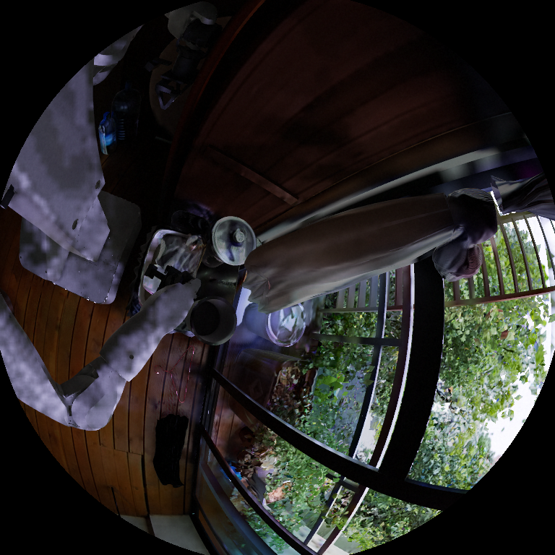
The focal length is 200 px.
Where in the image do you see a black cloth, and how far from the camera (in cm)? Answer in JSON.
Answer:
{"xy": [168, 455], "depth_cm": 75.1}

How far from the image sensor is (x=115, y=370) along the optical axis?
278 millimetres

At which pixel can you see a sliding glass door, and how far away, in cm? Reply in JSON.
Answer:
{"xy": [212, 479], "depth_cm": 65.0}

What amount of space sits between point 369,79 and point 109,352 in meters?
0.748

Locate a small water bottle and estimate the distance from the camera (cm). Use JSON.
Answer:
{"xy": [106, 144], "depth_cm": 71.0}

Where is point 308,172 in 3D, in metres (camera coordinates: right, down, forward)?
(0.089, -0.298, 0.501)

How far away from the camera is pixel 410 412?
25.7cm

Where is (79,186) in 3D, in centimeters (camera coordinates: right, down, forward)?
(-42.5, -19.5, 23.7)

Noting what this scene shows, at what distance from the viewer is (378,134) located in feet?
1.059

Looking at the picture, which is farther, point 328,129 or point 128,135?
point 128,135

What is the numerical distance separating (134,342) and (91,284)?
0.576 meters

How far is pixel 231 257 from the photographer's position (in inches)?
26.17

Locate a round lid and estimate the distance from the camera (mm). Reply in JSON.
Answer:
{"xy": [231, 238], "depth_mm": 662}

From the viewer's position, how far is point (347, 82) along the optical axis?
22.9cm

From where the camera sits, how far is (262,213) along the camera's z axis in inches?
29.47

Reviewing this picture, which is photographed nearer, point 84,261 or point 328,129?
point 328,129

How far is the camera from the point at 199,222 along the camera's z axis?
71.8 centimetres

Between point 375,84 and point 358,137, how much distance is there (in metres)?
0.145

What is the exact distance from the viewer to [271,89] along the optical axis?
27.8 cm

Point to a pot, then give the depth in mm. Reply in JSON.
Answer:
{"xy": [215, 316], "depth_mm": 872}

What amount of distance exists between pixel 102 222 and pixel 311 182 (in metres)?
0.799

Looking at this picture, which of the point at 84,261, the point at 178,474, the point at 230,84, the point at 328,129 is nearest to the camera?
the point at 230,84

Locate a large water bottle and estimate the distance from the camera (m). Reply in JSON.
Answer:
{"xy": [126, 133], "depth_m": 0.772}
